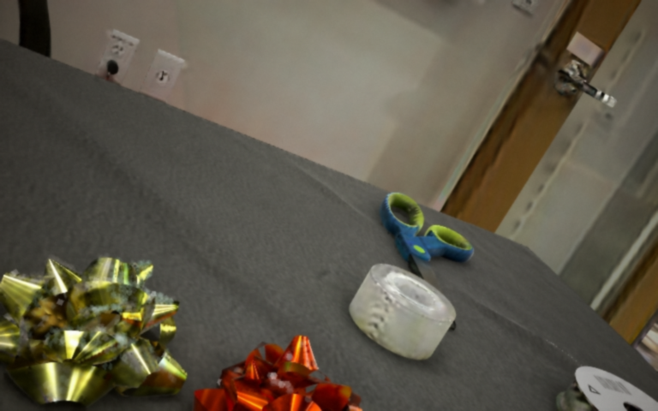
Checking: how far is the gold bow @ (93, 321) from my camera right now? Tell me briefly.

Roughly 24.1 cm from the viewpoint.

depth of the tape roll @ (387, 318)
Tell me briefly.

Somewhere near 38.5 cm.

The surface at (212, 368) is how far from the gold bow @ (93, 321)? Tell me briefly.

About 6.9 cm apart.

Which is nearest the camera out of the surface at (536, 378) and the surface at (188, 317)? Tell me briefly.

The surface at (188, 317) is closer to the camera.

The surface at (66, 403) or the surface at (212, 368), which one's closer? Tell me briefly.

That's the surface at (66, 403).

